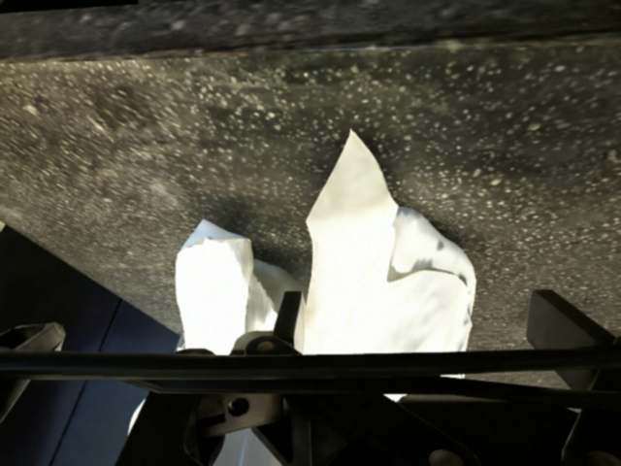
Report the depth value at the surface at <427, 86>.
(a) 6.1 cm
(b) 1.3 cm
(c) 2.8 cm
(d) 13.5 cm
d
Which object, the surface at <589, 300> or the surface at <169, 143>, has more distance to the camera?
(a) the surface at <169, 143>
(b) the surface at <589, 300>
b
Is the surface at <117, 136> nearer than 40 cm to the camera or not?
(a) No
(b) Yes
b
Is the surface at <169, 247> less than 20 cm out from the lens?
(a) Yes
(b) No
b
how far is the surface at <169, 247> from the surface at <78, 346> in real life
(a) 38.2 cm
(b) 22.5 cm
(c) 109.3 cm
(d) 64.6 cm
d
